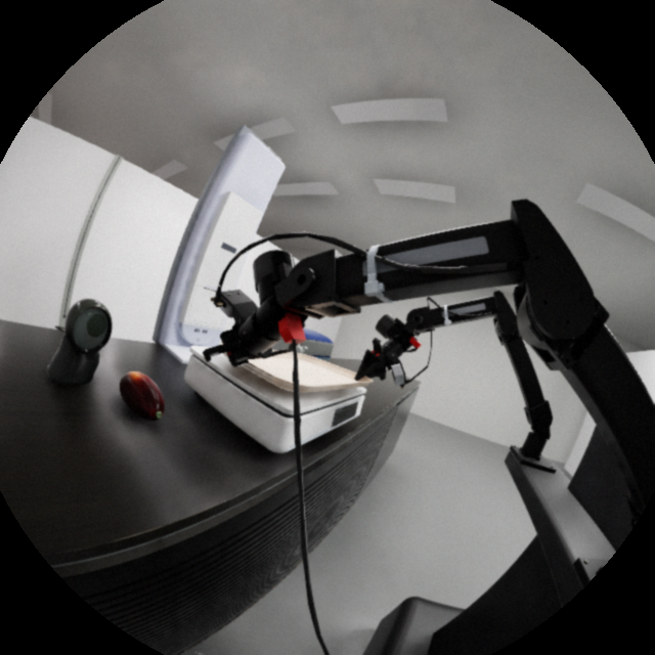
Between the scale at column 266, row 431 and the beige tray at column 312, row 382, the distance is 0.150 metres.
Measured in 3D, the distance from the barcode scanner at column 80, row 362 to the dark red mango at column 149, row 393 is 0.169 metres.
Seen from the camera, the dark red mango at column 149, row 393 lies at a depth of 0.314 metres.
